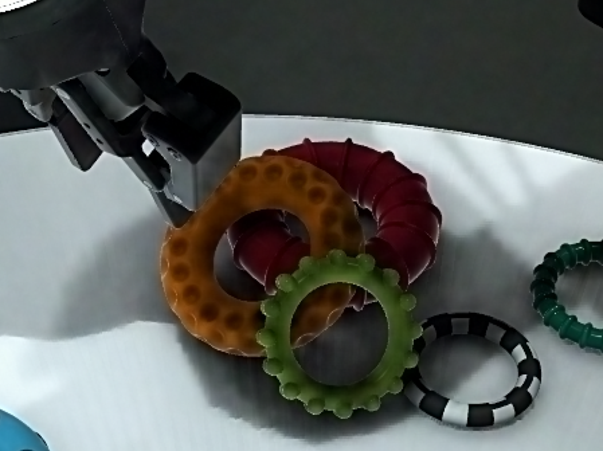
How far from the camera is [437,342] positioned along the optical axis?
2.848 feet

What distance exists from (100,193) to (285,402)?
146 millimetres

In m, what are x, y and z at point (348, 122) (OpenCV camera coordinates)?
(0.022, -0.049, 0.965)

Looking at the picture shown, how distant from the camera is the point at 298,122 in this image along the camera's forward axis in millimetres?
963

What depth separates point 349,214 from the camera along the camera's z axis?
84.7cm

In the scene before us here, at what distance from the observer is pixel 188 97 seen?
69.2 cm

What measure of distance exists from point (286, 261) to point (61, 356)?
0.103 metres

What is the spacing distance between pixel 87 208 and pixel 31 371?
3.91 inches

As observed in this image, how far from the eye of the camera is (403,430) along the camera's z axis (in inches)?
32.77

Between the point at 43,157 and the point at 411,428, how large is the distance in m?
0.224

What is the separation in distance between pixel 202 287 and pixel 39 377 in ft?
0.252

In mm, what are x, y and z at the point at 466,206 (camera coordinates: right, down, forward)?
(75, -9, 929)

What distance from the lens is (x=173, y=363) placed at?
85.1cm

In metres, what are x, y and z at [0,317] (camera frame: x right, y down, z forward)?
(-0.128, 0.039, 0.863)

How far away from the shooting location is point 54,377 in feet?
2.758

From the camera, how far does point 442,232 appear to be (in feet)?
3.005

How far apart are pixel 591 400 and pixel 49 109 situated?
0.848 ft

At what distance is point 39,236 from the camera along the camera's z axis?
2.948ft
